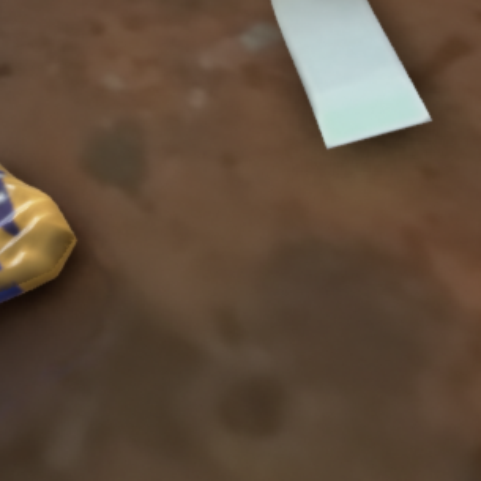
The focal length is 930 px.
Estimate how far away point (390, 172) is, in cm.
20.8
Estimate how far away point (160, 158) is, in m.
0.22
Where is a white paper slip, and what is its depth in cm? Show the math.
Position in the image: (354, 89)
Edge pixels: (288, 49), (375, 16)
Apparent span = sqrt((375 - 288)**2 + (49 - 16)**2) = 93 px
Actual span ~ 2.3 cm
Depth = focal length * actual span / apparent span = 930 * 2.3 / 93 = 23.0 cm
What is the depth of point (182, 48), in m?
0.24
